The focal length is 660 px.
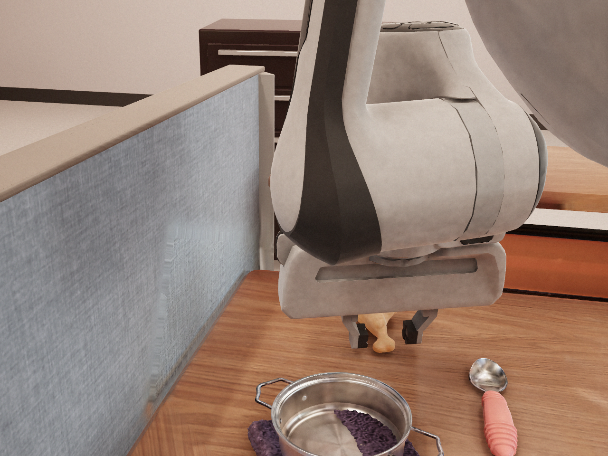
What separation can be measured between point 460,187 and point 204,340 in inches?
13.64

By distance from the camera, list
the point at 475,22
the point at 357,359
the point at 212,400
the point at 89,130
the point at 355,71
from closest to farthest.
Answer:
1. the point at 475,22
2. the point at 355,71
3. the point at 89,130
4. the point at 212,400
5. the point at 357,359

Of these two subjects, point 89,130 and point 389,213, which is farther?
point 89,130

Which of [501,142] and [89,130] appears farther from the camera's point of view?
[89,130]

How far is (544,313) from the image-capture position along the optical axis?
0.710 meters

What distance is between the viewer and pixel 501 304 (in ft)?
2.383

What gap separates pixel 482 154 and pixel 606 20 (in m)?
0.347

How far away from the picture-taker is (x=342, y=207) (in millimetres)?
376

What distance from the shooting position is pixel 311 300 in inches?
22.48

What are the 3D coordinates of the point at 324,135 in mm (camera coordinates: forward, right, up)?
(373, 11, 52)

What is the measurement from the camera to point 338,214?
0.378 meters

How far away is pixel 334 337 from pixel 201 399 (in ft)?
0.516

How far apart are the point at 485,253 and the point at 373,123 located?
0.226m

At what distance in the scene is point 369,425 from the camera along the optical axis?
50.2 centimetres

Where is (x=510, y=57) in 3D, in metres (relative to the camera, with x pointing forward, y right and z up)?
(0.083, 0.026, 0.021)

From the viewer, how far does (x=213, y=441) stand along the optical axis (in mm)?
509

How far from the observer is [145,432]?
0.518 meters
